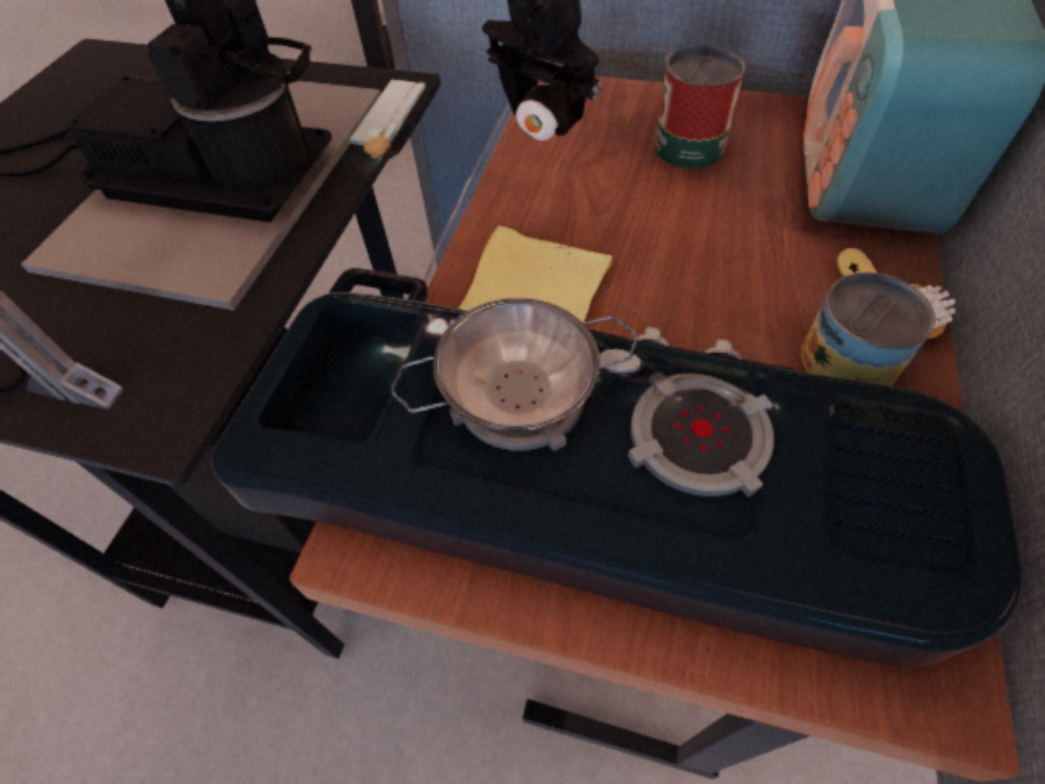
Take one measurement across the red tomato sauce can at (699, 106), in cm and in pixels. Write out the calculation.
True size ≈ 6.3 cm
Opposite edges: (661, 103), (734, 110)
Apparent size = √((734 − 661)² + (110 − 103)²) = 73 px
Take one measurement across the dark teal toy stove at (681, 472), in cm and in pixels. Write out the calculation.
True size ≈ 44.6 cm
Opposite edges: (263, 368), (1020, 557)
Apparent size = √((1020 − 263)² + (557 − 368)²) = 780 px
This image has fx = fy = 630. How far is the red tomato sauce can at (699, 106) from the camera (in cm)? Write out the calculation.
Distance from the camera = focal length × true size ÷ apparent size = 630 × 6.3 ÷ 73 = 54.4 cm
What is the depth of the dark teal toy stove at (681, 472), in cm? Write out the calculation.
Distance from the camera = focal length × true size ÷ apparent size = 630 × 44.6 ÷ 780 = 36.0 cm
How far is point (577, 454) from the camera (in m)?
0.37
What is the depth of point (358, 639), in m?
1.05
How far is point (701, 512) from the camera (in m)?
0.35
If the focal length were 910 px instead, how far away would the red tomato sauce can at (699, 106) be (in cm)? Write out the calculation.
Distance from the camera = focal length × true size ÷ apparent size = 910 × 6.3 ÷ 73 = 78.5 cm
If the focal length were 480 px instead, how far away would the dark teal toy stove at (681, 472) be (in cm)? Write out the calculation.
Distance from the camera = focal length × true size ÷ apparent size = 480 × 44.6 ÷ 780 = 27.4 cm
